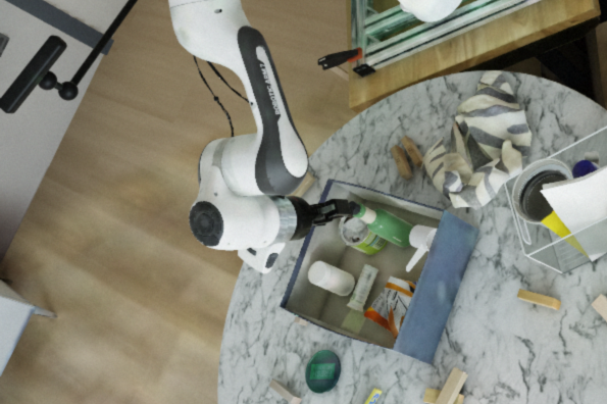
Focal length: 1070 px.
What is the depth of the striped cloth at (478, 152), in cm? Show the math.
Real size ≈ 23.3 cm
Opposite edges: (445, 196), (518, 102)
Apparent size = √((518 - 445)² + (196 - 102)²) = 119 px
Depth = focal length · real size / apparent size = 1070 · 23.3 / 119 = 209.5 cm
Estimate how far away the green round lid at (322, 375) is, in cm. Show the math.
Real size ≈ 8.6 cm
Opposite edges: (322, 349), (322, 393)
Apparent size = 393 - 349 = 44 px
Depth = focal length · real size / apparent size = 1070 · 8.6 / 44 = 209.1 cm
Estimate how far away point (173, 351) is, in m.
3.468
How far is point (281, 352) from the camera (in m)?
2.173
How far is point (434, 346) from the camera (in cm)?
194.2
